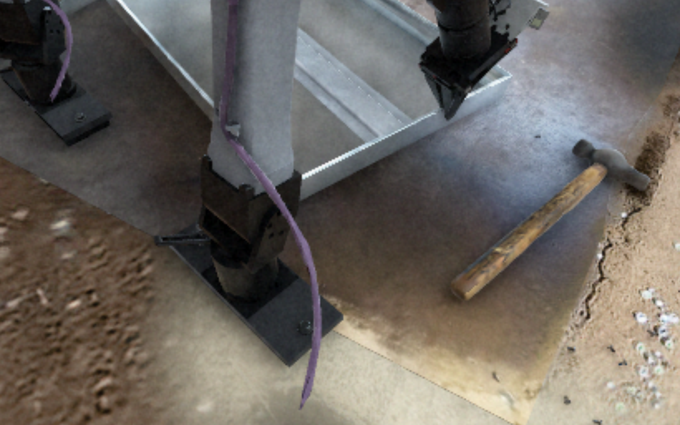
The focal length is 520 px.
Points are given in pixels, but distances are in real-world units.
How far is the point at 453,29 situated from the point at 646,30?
1.720 feet

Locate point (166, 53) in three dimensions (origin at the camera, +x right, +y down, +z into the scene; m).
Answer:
(-0.254, -0.231, 0.762)

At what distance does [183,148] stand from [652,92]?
69.7 cm

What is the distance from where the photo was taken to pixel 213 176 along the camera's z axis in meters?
0.450

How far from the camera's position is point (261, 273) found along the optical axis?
1.659 feet

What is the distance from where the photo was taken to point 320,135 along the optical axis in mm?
719

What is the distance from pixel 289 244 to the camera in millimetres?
612

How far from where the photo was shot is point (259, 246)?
46.0 centimetres

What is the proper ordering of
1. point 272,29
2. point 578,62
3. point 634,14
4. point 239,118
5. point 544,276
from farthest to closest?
point 634,14
point 578,62
point 544,276
point 239,118
point 272,29

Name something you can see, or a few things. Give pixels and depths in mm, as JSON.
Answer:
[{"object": "hammer", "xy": [495, 263], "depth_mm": 567}]

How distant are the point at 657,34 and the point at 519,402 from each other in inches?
28.79

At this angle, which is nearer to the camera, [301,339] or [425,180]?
[301,339]

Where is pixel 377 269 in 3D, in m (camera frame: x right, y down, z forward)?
(0.042, 0.065, 0.588)

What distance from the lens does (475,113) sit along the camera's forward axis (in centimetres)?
76.7

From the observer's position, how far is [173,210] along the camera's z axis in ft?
2.127

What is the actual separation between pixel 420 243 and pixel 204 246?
0.813 feet

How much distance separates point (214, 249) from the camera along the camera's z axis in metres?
0.503

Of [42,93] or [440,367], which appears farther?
[42,93]
